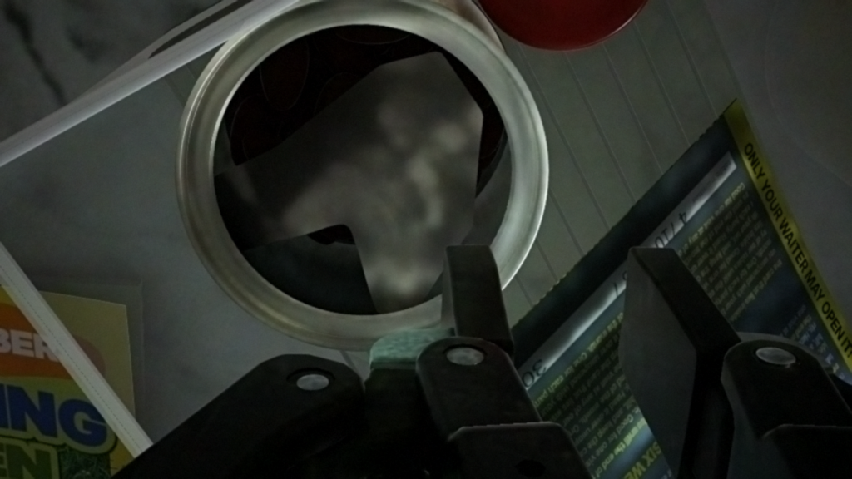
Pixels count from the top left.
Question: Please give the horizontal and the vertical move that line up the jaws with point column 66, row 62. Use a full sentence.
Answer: The end effector points straight at point column 66, row 62 after shifting 11.4 centimeters left and 1.3 centimeters up.

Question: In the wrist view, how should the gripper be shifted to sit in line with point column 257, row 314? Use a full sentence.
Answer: The horizontal and vertical correction to target point column 257, row 314 is 5.8 centimeters left and 3.3 centimeters down.

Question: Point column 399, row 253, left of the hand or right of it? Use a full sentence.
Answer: Aligning the TCP with point column 399, row 253 requires a shift to the left.

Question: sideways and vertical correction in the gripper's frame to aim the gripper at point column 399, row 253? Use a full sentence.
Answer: The sideways and vertical offset from the gripper's axis to point column 399, row 253 is 2.4 centimeters left and 2.3 centimeters down.

